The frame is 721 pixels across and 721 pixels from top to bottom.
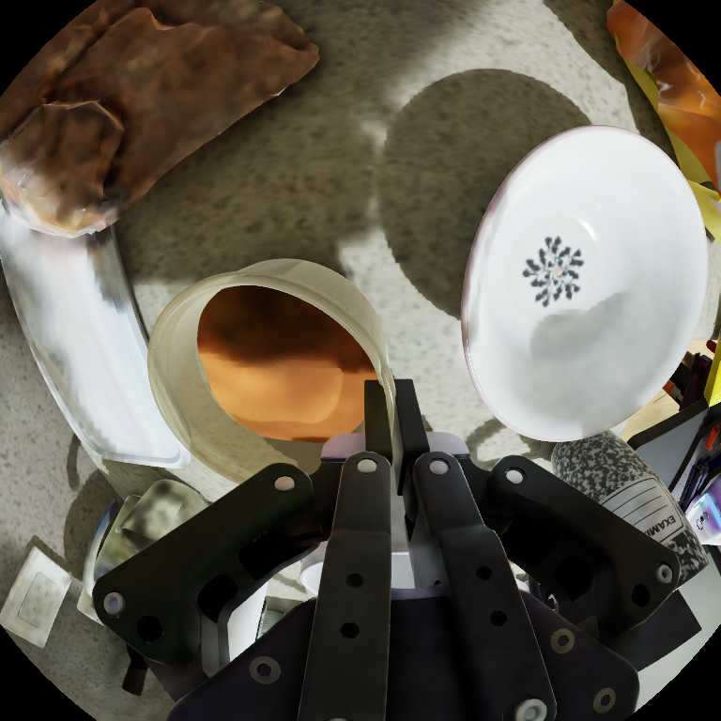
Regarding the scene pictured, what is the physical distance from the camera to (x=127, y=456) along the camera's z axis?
22.9cm

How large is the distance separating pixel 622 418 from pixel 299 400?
173mm

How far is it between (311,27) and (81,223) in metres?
0.15

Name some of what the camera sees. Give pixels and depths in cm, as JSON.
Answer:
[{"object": "white bowl", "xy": [556, 295], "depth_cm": 15.2}]

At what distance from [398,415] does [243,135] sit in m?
0.15

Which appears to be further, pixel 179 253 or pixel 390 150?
pixel 179 253

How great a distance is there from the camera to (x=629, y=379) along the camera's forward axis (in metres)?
0.13

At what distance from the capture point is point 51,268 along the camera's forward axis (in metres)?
0.14

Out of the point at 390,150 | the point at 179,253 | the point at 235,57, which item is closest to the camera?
the point at 235,57

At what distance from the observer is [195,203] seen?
14.0 cm

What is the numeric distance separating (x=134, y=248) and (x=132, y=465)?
250 millimetres

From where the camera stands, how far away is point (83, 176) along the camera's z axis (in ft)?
0.25

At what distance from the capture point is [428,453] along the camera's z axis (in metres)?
0.07

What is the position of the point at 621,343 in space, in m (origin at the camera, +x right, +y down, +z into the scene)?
(0.155, -0.010, 0.137)

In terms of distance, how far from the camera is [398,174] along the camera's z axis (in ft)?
0.43

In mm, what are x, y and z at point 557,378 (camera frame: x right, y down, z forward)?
(112, 10, 150)

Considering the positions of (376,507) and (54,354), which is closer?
(376,507)

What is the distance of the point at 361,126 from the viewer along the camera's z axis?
121mm
